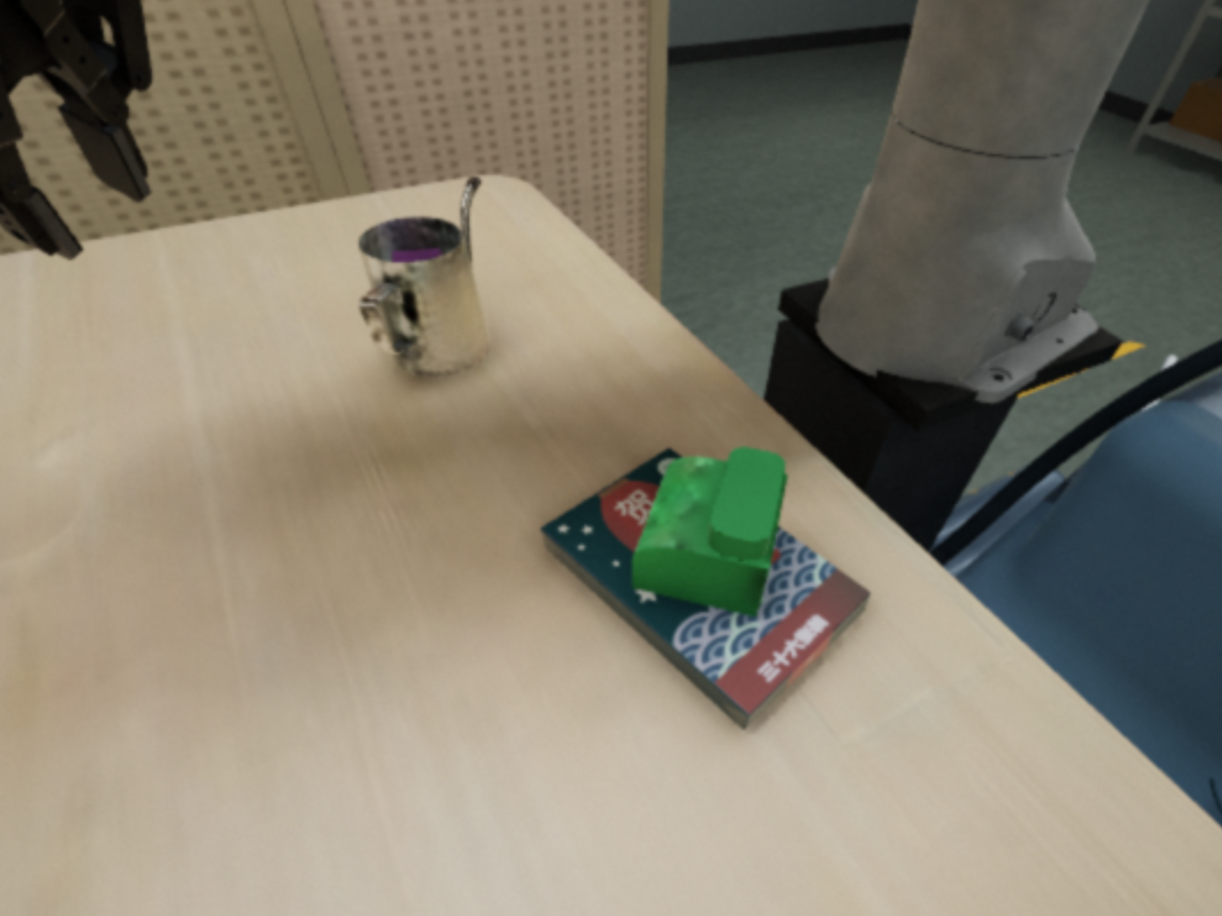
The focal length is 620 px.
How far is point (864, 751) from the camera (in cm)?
27.9
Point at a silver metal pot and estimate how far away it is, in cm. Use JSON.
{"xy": [419, 309], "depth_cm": 39.7}
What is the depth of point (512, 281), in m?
0.523
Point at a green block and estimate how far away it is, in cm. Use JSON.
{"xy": [686, 525], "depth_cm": 28.3}
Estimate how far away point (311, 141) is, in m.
0.823
